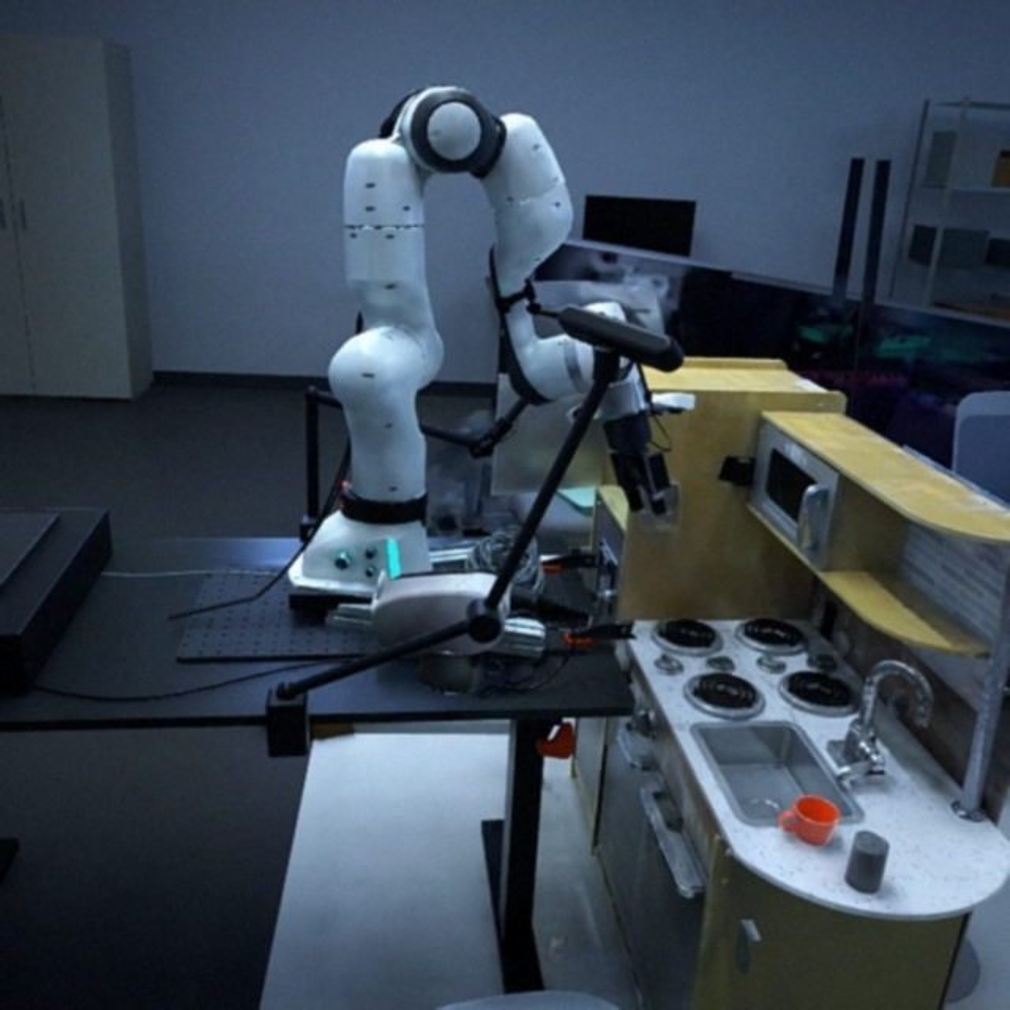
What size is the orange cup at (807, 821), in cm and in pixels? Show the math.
Physical size ~ 6.3 cm
Edges: (799, 839), (819, 798)
Apparent size = sqrt((819 - 799)**2 + (839 - 798)**2) = 46 px
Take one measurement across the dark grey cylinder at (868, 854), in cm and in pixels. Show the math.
Physical size ~ 7.2 cm
Edges: (860, 891), (874, 833)
Apparent size = sqrt((874 - 860)**2 + (891 - 833)**2) = 60 px
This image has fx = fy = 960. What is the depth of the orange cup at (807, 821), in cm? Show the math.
Distance = focal length * physical size / apparent size = 960 * 6.3 / 46 = 131.5 cm
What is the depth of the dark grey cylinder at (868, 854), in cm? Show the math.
Distance = focal length * physical size / apparent size = 960 * 7.2 / 60 = 115.2 cm
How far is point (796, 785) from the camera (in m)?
1.498
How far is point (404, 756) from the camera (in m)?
2.337
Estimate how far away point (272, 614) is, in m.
1.476
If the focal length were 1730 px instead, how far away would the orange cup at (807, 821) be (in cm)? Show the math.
Distance = focal length * physical size / apparent size = 1730 * 6.3 / 46 = 236.9 cm
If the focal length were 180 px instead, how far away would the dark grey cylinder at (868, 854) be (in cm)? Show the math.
Distance = focal length * physical size / apparent size = 180 * 7.2 / 60 = 21.6 cm
